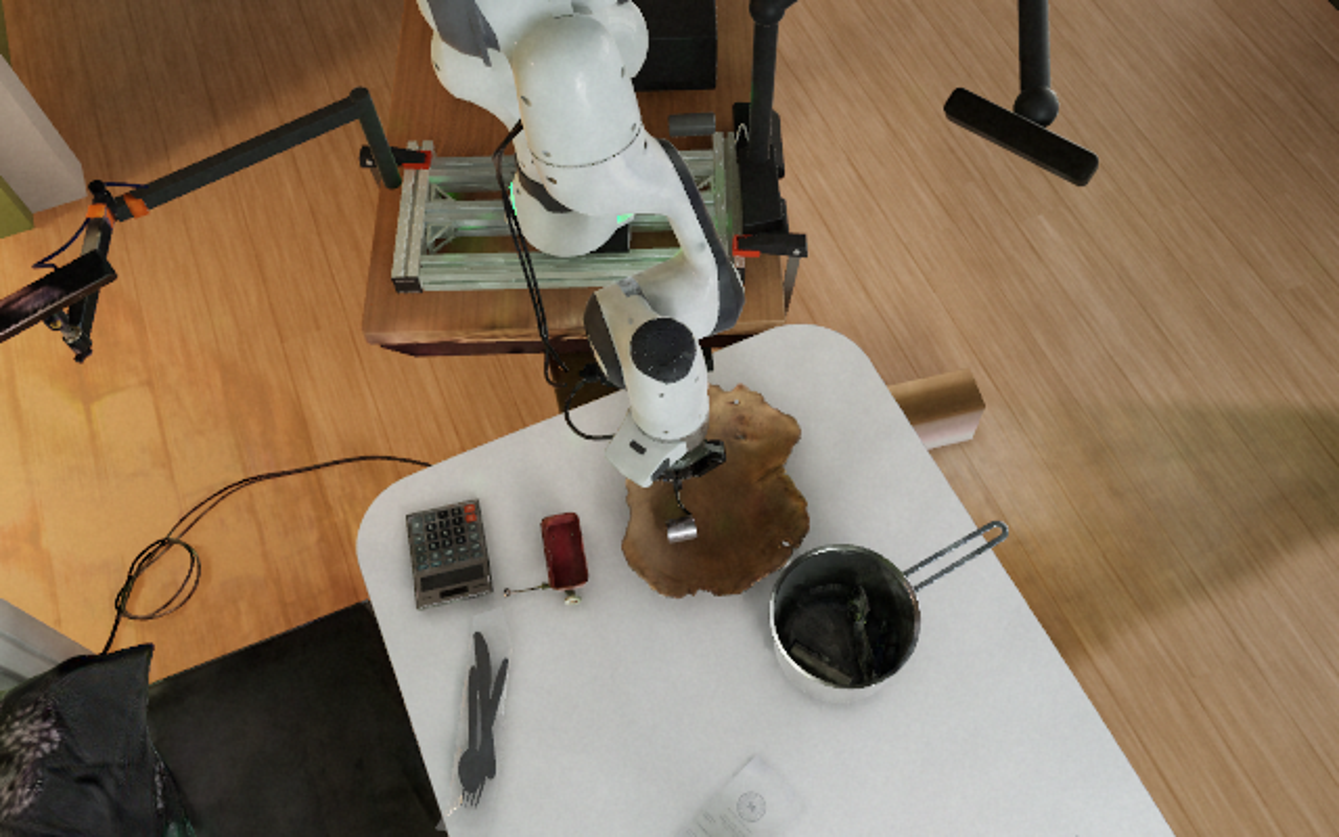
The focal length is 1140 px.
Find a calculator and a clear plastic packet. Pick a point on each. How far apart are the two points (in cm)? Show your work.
Calculator: pixel (461, 570), depth ≈ 147.0 cm
Clear plastic packet: pixel (490, 660), depth ≈ 141.8 cm
Difference in the image plane ≈ 11.4 cm
Depth difference = 147.0 − 141.8 = 5.2 cm
Distance = √(difference in the image plane² + depth difference²) = √(11.4² + 5.2²) = 12.5 cm
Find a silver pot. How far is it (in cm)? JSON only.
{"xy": [816, 593], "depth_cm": 144.8}
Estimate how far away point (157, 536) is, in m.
2.331
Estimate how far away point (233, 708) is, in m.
1.624
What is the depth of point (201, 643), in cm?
221.9
